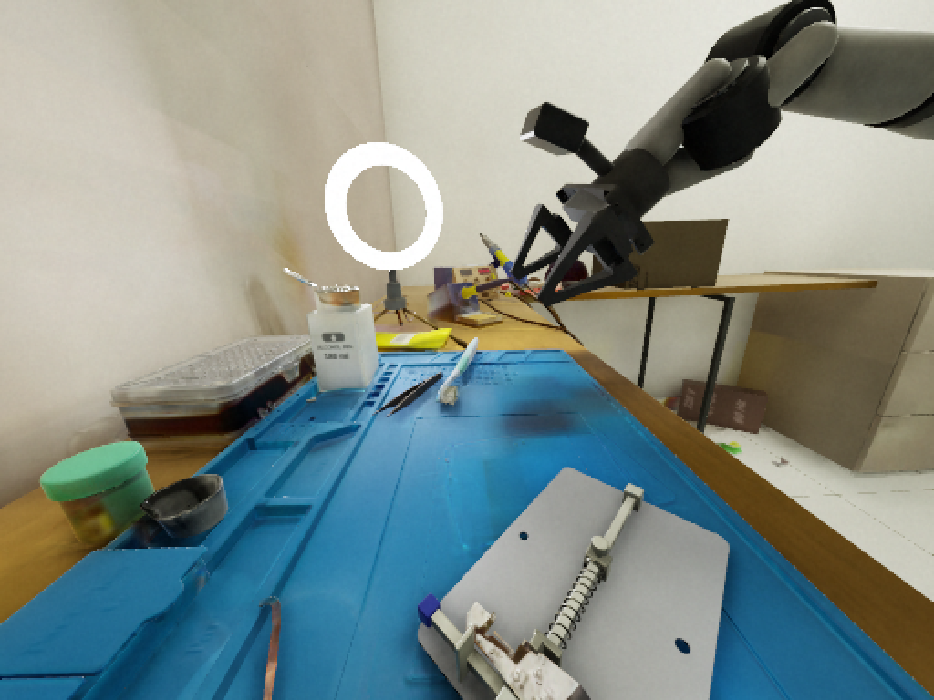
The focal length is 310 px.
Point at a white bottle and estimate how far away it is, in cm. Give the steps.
Position in the image: (343, 332)
Edges: (339, 311), (348, 389)
Apparent size = sqrt((348 - 339)**2 + (389 - 311)**2) = 79 px
True size ~ 8.0 cm
Distance from the camera = focal length * true size / apparent size = 310 * 8.0 / 79 = 31.4 cm
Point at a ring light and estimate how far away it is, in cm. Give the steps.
Position in the image: (429, 190)
Edges: (334, 234), (437, 236)
Apparent size = sqrt((437 - 334)**2 + (236 - 234)**2) = 103 px
True size ~ 14.4 cm
Distance from the camera = focal length * true size / apparent size = 310 * 14.4 / 103 = 43.3 cm
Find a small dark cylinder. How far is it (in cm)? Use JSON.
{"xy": [176, 500], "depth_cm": 16.6}
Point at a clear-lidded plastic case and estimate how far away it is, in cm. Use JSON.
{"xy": [232, 383], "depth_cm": 22.5}
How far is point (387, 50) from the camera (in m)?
1.194
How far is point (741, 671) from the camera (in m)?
0.101
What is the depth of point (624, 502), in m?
0.156
